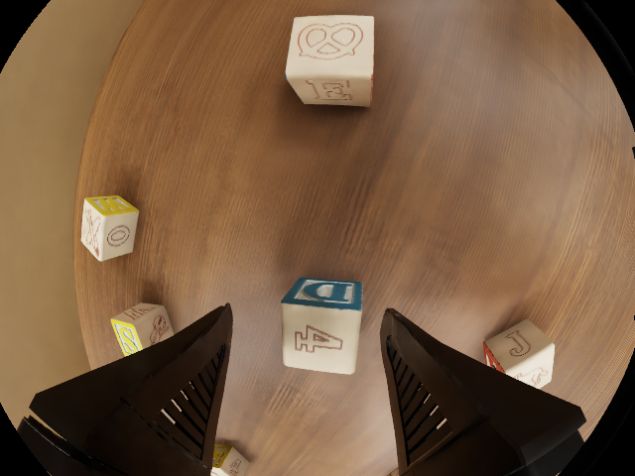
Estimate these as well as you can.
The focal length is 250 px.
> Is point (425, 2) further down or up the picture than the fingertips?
Up.
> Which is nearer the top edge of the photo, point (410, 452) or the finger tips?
The finger tips.
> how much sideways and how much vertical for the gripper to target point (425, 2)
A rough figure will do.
6 cm to the right / 15 cm up.
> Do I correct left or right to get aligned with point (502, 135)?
Right.
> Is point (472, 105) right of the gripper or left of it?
Right.
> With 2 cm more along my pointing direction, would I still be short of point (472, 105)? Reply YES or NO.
YES.
